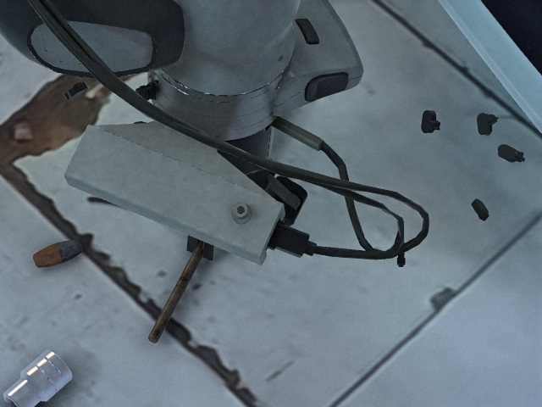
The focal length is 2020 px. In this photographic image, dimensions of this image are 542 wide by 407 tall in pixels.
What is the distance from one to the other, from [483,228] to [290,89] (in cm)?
25.8

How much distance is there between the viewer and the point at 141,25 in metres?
1.129

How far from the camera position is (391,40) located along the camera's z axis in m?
1.503

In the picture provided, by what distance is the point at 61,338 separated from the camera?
53.99 inches

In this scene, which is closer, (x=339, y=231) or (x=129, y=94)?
(x=129, y=94)

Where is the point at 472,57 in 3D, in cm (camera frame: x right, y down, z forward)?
(14.9, -10.8, 149.7)

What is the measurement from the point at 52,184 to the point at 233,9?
33.9cm

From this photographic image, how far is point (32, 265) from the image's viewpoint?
1.399 m

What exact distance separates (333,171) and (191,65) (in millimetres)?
280

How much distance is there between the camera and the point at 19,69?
1480mm

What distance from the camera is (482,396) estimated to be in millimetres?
1360

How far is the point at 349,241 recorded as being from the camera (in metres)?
1.416

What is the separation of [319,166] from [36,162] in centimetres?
20.2

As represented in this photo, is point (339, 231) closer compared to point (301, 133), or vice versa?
point (301, 133)

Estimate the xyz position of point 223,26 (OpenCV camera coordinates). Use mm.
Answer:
(-27, -100, 1146)

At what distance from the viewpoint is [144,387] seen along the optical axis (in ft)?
4.446
